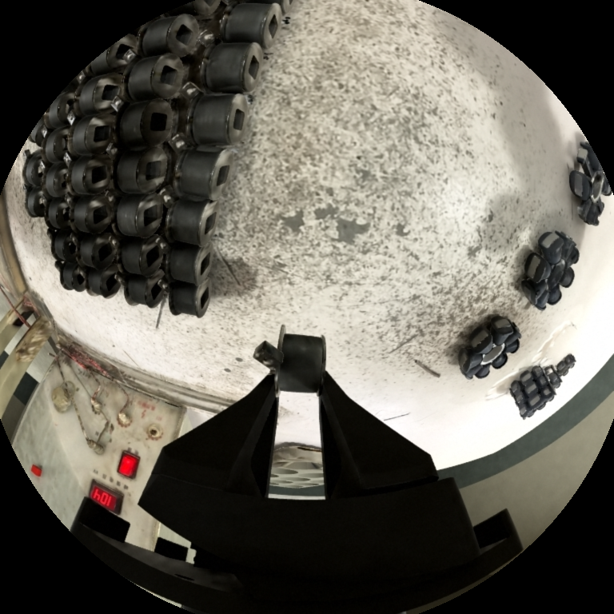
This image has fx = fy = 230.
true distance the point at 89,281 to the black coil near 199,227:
13 cm
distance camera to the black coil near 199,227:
10 cm
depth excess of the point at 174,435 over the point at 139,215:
14 cm
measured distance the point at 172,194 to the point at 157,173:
3 cm
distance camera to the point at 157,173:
10 cm
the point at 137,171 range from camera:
8 cm
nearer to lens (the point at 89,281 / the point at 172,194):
The point at 172,194
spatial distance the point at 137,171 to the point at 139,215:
3 cm
